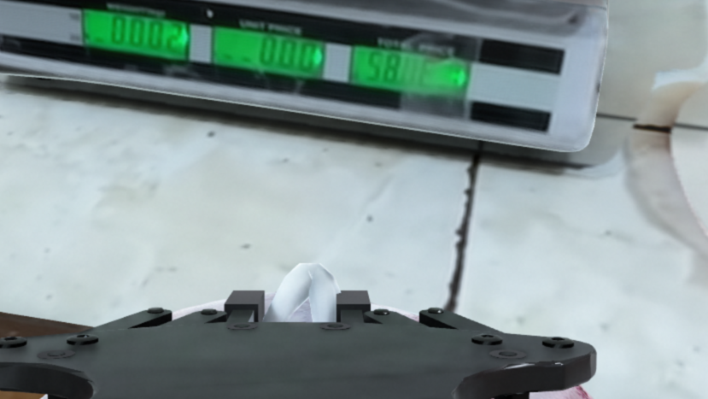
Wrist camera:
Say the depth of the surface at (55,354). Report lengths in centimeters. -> Estimated at 12.3 centimeters.
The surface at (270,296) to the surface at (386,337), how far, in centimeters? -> Around 8.9 centimeters, point to point.
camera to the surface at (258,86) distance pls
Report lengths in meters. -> Roughly 0.431 meters.
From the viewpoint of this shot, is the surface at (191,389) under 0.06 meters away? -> No.
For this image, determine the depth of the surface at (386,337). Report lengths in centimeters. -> The depth is 13.6 centimeters.
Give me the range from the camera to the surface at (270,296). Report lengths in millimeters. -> 221 millimeters.
